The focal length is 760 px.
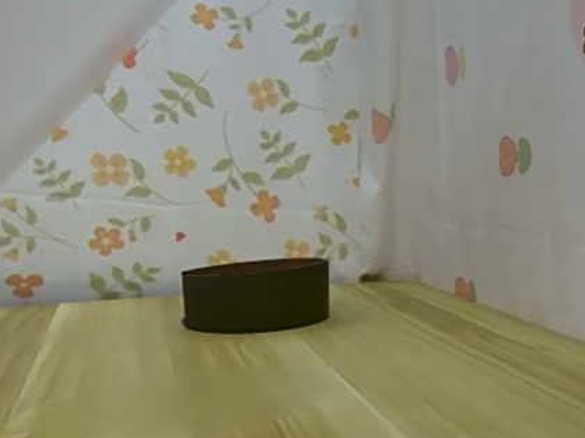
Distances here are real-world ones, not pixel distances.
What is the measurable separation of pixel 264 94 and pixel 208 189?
0.371 ft

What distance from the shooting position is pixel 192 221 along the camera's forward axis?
31.38 inches

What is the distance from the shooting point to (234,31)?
79.4 centimetres

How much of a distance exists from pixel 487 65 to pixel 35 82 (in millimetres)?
417

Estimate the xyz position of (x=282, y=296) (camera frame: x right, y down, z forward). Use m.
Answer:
(-0.006, 0.059, 0.589)

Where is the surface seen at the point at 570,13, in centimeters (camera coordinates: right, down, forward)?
(18.9, -14.2, 50.3)

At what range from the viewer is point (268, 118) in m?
0.807

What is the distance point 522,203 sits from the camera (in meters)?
0.576

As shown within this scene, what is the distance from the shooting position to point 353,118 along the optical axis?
31.52 inches

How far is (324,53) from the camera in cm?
81.0

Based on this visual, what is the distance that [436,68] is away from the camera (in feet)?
2.374

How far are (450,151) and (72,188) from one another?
0.360 metres

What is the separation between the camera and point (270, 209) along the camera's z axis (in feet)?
2.644
